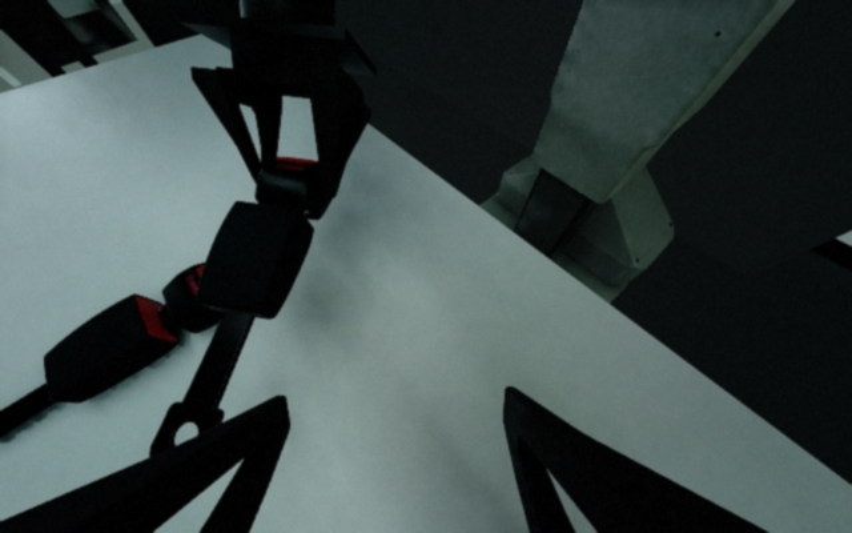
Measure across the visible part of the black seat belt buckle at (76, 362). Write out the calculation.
Physical size ≈ 4.9 cm
Edges: (62, 339), (96, 395)
Apparent size = √((96 - 62)² + (395 - 339)²) = 66 px
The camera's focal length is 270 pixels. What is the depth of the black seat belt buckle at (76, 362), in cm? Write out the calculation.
Distance = focal length · physical size / apparent size = 270 · 4.9 / 66 = 20.0 cm
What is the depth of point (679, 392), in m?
0.213
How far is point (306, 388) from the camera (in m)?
0.215
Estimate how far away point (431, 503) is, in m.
0.180
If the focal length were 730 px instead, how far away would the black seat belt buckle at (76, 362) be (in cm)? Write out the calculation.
Distance = focal length · physical size / apparent size = 730 · 4.9 / 66 = 54.2 cm
